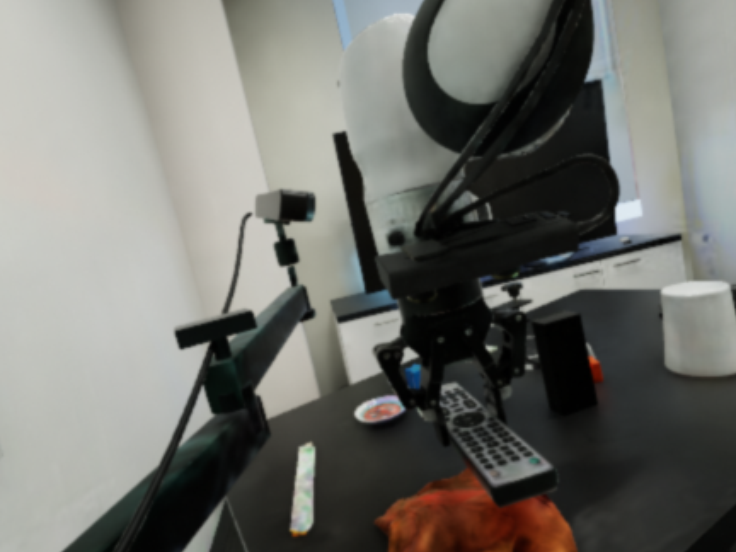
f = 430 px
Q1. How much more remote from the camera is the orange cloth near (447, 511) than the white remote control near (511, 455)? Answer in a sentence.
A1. The orange cloth near (447, 511) is 7.0 cm farther back.

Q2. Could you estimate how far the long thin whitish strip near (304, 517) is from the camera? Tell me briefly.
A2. Approximately 46.8 cm.

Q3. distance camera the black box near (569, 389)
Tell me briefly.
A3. Roughly 56.6 cm.

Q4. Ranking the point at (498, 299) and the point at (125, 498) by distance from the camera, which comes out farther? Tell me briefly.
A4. Looks like the point at (498, 299).

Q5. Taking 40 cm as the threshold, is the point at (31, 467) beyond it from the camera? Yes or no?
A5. yes

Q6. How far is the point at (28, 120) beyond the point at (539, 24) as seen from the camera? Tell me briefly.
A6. Just about 86.4 cm.

